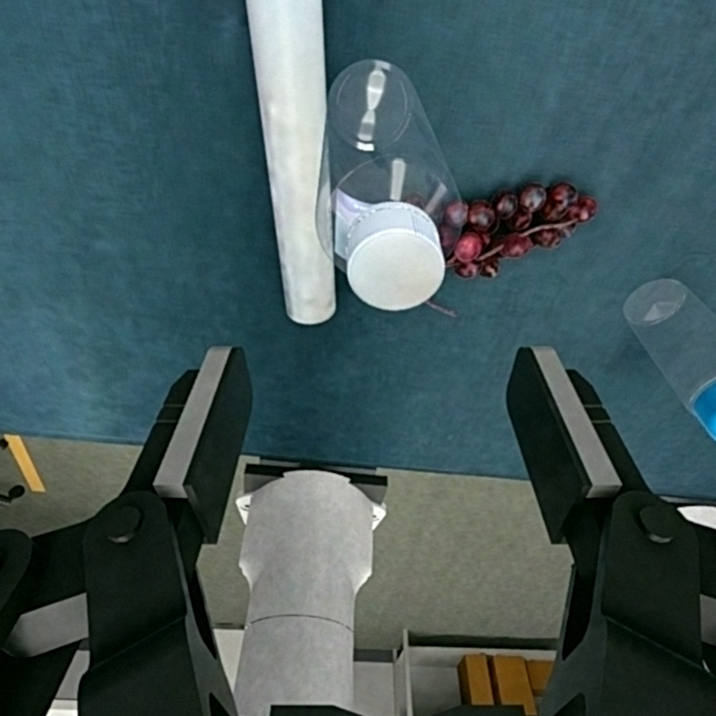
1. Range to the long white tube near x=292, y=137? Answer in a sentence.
The depth of the long white tube near x=292, y=137 is 0.241 m.
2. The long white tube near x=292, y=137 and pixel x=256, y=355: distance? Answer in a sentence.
The distance separating the long white tube near x=292, y=137 and pixel x=256, y=355 is roughly 0.225 m.
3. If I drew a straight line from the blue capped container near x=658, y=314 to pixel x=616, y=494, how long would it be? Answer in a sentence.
The 3D distance between the blue capped container near x=658, y=314 and pixel x=616, y=494 comes to 0.315 m.
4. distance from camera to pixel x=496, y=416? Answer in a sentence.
In camera coordinates, pixel x=496, y=416 has a depth of 0.480 m.
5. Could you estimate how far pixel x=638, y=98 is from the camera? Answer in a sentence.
From the lens, pixel x=638, y=98 is about 0.256 m away.
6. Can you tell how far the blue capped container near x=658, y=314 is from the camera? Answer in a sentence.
The estimated depth of the blue capped container near x=658, y=314 from the camera is 0.333 m.
